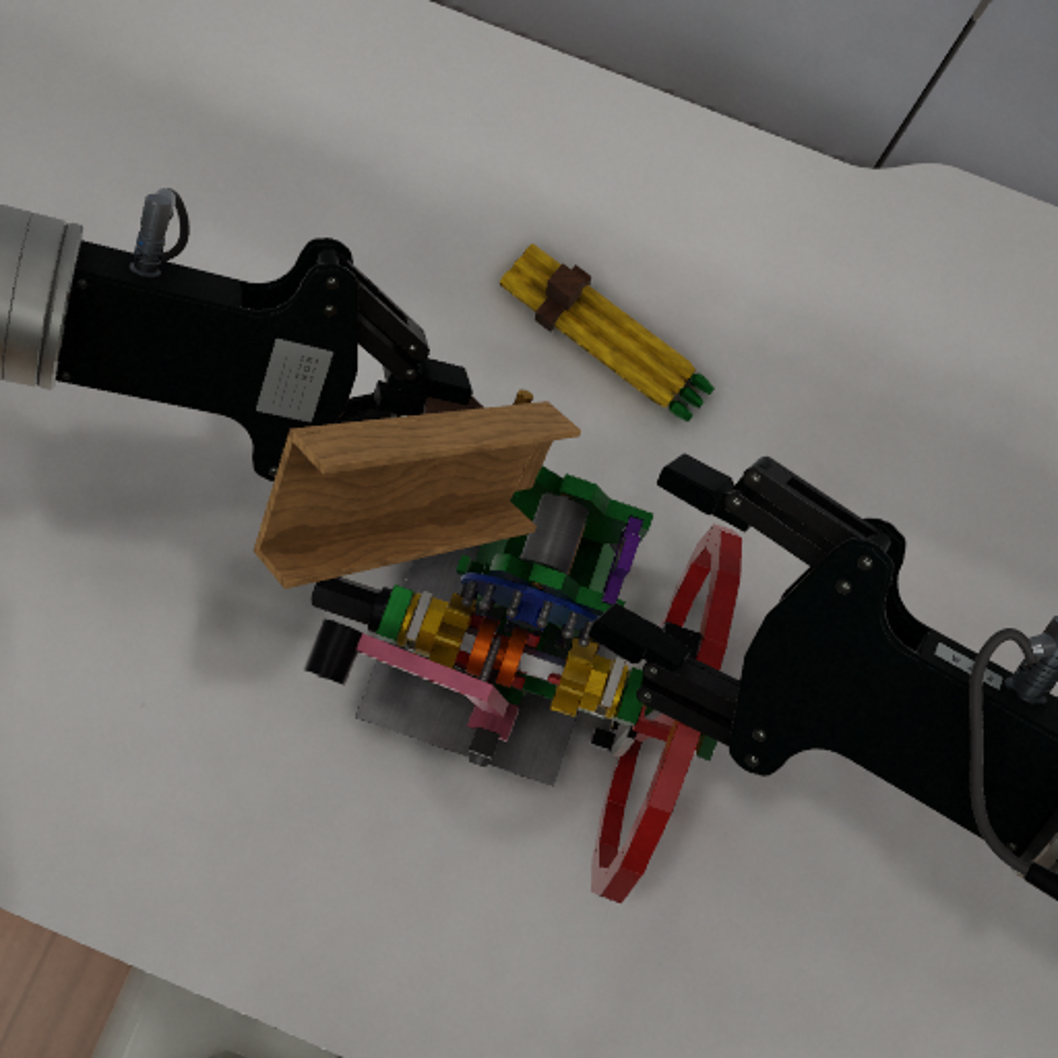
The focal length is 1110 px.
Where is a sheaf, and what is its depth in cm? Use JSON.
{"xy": [571, 292], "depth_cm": 62.4}
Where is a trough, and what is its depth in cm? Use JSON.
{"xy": [354, 511], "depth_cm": 36.7}
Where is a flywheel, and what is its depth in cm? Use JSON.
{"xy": [645, 833], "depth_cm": 43.4}
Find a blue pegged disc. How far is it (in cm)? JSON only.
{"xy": [525, 600], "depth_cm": 50.7}
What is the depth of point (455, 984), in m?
0.578
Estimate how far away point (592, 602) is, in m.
0.490
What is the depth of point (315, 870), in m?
0.587
